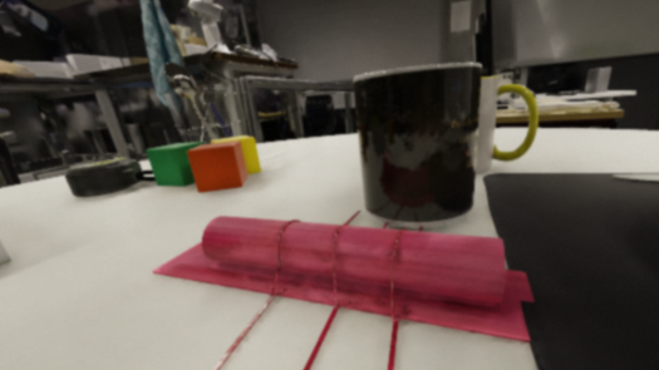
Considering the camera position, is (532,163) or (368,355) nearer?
(368,355)

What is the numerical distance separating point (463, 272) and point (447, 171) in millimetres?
86

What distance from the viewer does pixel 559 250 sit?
0.463 ft

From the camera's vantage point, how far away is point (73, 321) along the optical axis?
5.67 inches

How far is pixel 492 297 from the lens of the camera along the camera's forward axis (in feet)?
0.341

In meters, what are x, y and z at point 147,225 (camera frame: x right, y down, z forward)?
(-0.156, 0.036, 0.262)

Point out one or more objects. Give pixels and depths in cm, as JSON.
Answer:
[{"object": "dark mug", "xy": [436, 107], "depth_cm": 16.6}, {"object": "pink roll", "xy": [421, 267], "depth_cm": 11.3}, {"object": "white mug", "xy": [483, 166], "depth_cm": 29.1}, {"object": "red cube", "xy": [216, 176], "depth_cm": 34.1}, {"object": "black tape measure", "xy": [128, 172], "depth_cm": 39.8}]

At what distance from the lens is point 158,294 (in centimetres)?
15.7

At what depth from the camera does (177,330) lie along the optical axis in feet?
0.418

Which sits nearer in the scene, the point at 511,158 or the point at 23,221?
the point at 511,158

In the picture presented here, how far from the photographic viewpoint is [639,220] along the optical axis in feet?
0.523

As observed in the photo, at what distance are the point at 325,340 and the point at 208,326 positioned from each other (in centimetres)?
5.4

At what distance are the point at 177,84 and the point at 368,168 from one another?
0.323 meters

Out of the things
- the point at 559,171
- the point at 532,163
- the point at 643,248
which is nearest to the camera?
the point at 643,248

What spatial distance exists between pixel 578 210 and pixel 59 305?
12.49 inches

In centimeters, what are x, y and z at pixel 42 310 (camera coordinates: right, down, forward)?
(-14.6, 6.5, 15.7)

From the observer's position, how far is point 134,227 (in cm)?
25.9

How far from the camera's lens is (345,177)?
342 mm
